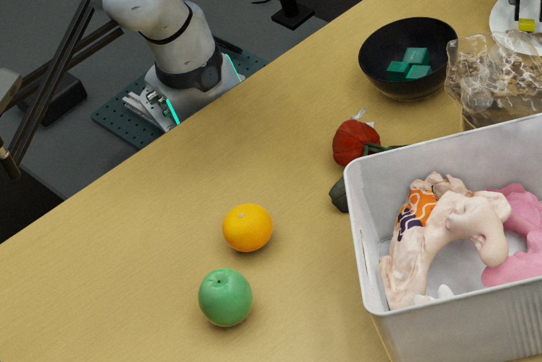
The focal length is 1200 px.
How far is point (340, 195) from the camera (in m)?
1.849
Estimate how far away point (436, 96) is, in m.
2.009
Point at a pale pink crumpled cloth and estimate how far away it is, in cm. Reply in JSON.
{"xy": [457, 213], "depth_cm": 161.6}
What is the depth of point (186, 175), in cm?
201.7
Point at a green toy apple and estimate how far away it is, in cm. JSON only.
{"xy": [215, 291], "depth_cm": 170.1}
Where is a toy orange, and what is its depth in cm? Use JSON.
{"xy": [239, 223], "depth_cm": 181.2}
